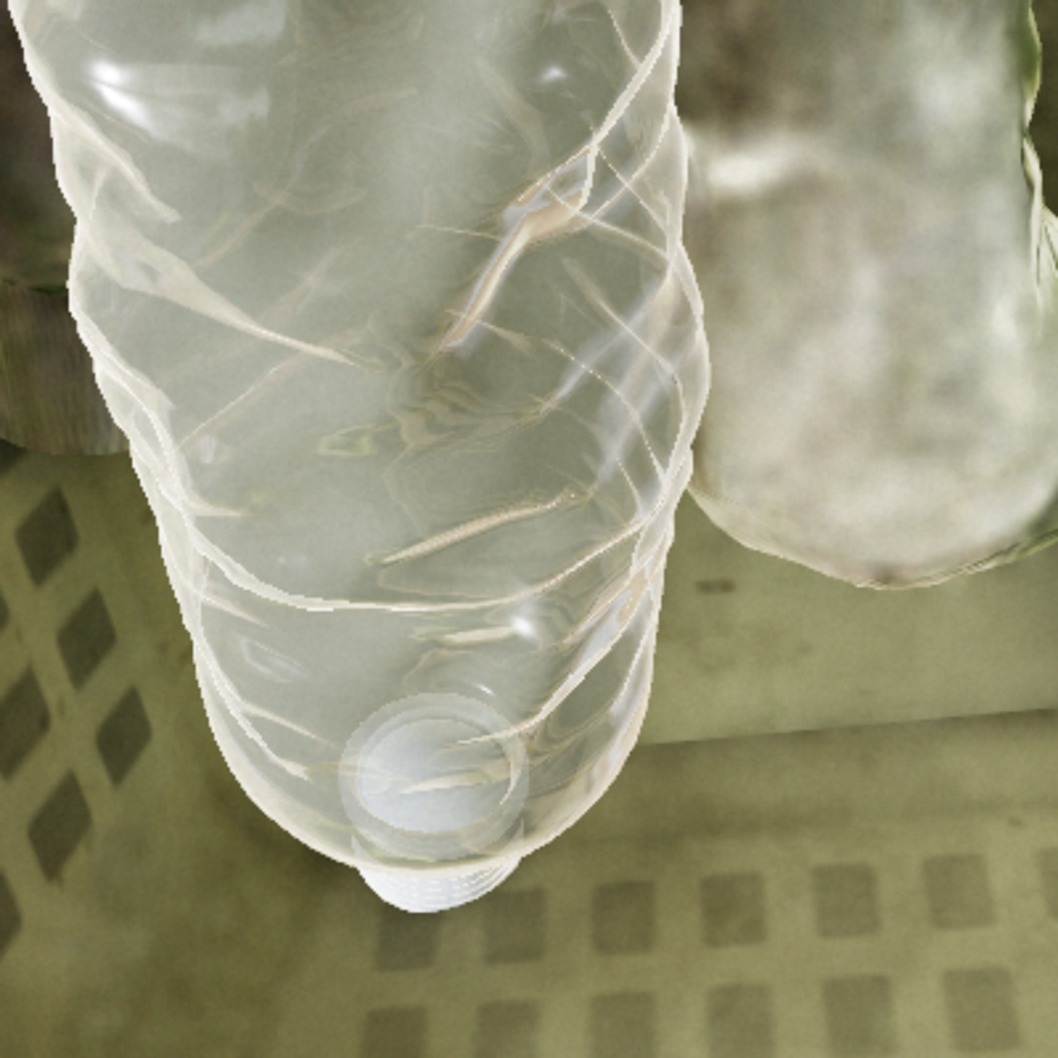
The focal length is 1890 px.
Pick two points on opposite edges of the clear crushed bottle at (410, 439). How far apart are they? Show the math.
Real size ~ 7.2 cm
Edge pixels: (132, 463), (700, 415)
Size in the image = sqrt((700 - 132)**2 + (463 - 415)**2) = 570 px
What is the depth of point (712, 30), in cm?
22.8
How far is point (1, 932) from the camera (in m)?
0.277
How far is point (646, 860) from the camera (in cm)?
33.7
